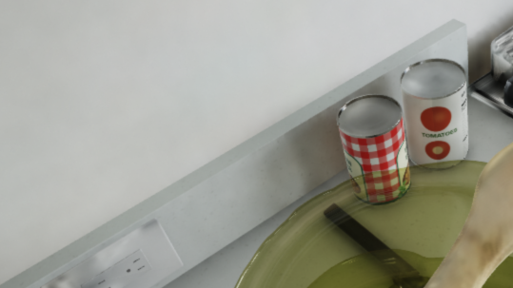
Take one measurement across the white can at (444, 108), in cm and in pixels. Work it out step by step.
True size ~ 7.2 cm
Edges: (403, 113), (467, 106)
Size in the image = sqrt((467 - 403)**2 + (113 - 106)**2) = 64 px
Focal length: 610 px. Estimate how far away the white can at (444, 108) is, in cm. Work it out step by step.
Distance = focal length * true size / size in the image = 610 * 7.2 / 64 = 68.6 cm
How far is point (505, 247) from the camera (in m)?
0.348
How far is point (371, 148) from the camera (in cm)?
65.1
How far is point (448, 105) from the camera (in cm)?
67.5
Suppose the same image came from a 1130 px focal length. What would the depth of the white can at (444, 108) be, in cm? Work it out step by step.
Distance = focal length * true size / size in the image = 1130 * 7.2 / 64 = 127.1 cm
